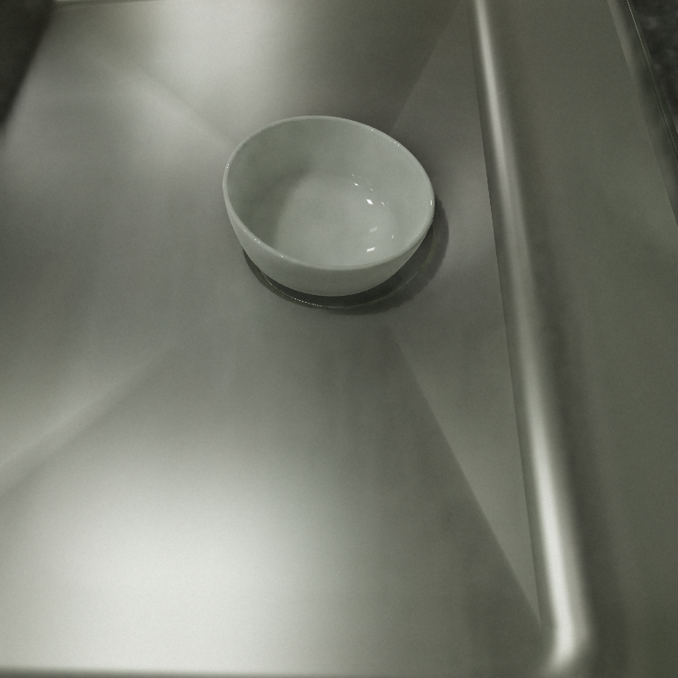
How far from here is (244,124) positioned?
0.424 meters

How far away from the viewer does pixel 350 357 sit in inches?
12.87

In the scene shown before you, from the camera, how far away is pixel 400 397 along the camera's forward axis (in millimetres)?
311

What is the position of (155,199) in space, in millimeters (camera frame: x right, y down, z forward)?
(-116, -88, 395)

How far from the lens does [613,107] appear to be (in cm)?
23.9

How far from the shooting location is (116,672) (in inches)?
10.07

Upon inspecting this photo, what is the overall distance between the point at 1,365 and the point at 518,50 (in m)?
0.365

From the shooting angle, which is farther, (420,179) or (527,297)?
(420,179)

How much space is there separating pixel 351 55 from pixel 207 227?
0.571 feet

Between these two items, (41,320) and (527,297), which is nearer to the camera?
(527,297)

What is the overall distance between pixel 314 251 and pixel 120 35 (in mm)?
258

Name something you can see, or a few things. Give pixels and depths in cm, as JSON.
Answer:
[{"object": "white bowl", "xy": [294, 201], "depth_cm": 39.2}]

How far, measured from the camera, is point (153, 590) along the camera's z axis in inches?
10.73

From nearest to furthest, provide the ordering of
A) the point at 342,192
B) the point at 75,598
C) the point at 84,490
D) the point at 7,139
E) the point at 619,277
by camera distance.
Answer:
the point at 619,277
the point at 75,598
the point at 84,490
the point at 342,192
the point at 7,139

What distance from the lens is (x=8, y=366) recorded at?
339 mm

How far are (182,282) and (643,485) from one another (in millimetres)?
257

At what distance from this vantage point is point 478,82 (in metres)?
0.415

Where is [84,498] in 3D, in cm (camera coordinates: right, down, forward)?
(-12.1, 7.6, 29.8)
